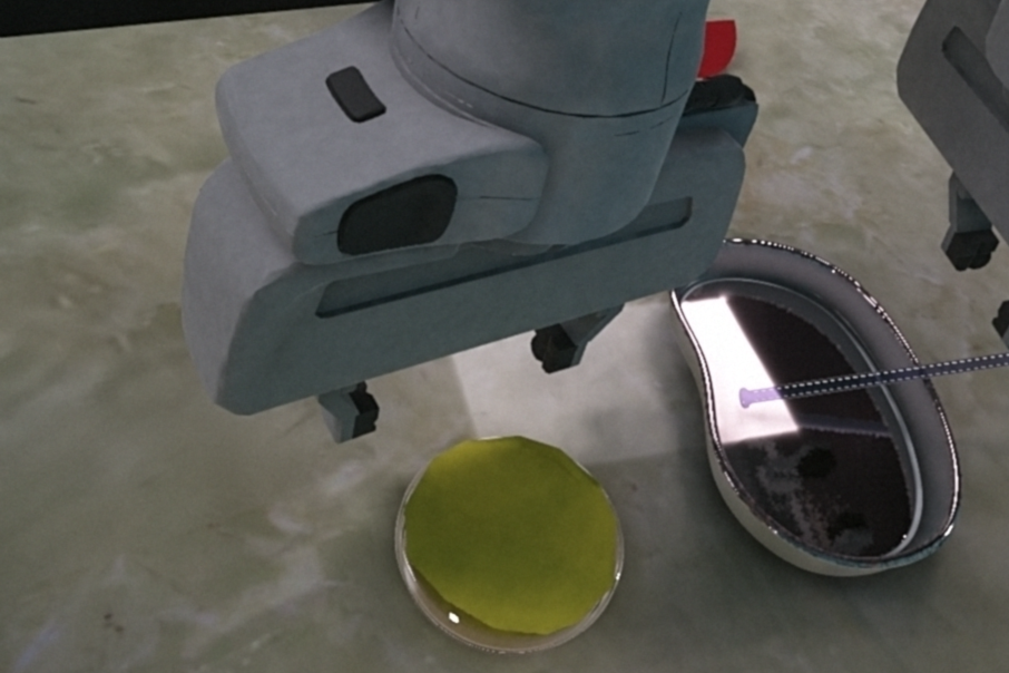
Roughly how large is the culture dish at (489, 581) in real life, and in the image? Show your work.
Actual size ≈ 8.6 cm
Edges: (401, 507), (617, 579)
Size in pixels = √((617 − 401)² + (579 − 507)²) = 228 px
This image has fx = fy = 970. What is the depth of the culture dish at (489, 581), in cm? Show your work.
Depth = focal length × actual size / size in pixels = 970 × 8.6 / 228 = 36.6 cm
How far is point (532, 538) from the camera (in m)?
0.369
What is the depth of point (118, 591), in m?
0.336
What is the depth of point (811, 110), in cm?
68.8
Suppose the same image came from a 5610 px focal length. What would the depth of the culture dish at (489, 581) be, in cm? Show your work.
Depth = focal length × actual size / size in pixels = 5610 × 8.6 / 228 = 211.6 cm
